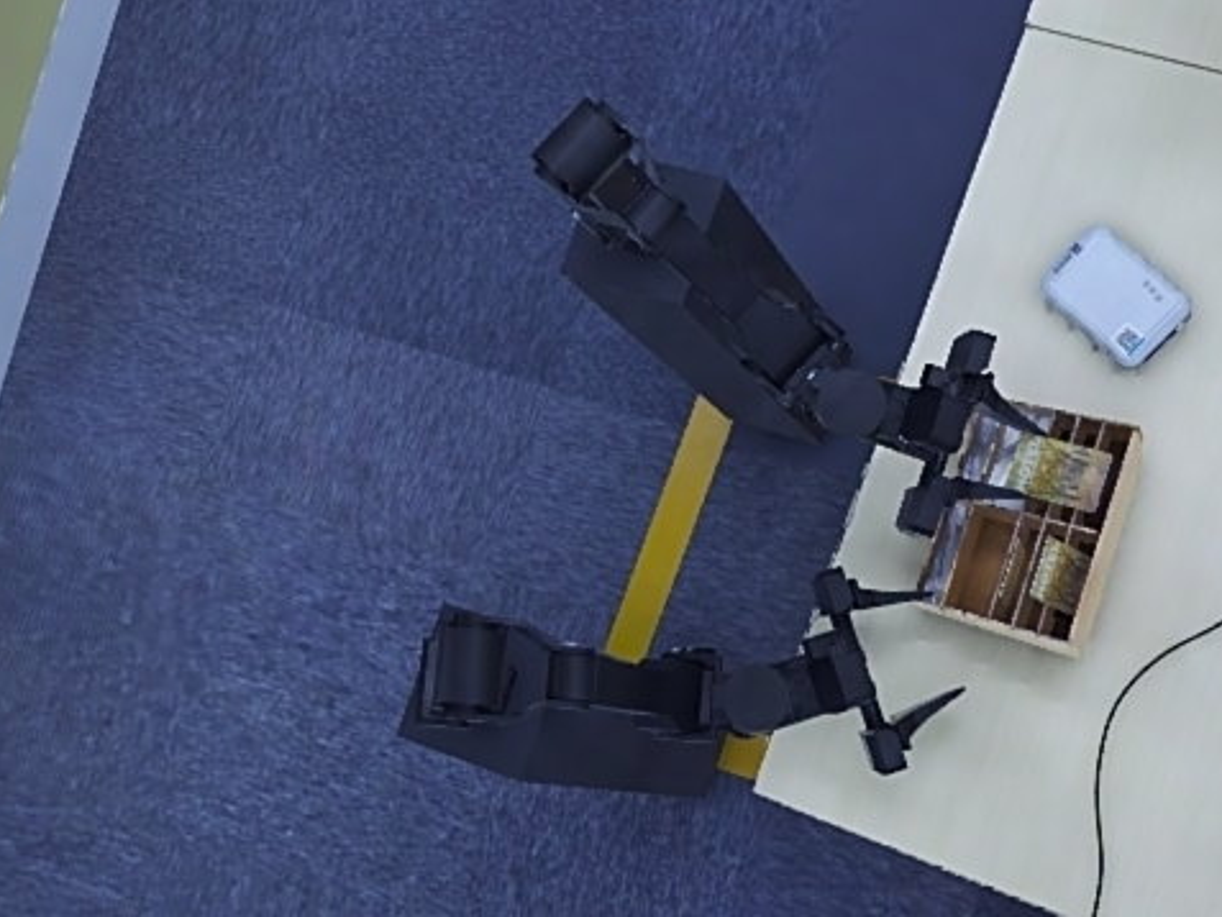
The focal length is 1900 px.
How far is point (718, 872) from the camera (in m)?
2.513
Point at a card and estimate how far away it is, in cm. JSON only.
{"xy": [1036, 475], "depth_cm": 167.0}
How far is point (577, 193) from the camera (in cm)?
157.6
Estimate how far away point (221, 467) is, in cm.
285.6
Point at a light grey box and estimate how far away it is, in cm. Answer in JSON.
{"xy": [1090, 298], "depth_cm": 179.3}
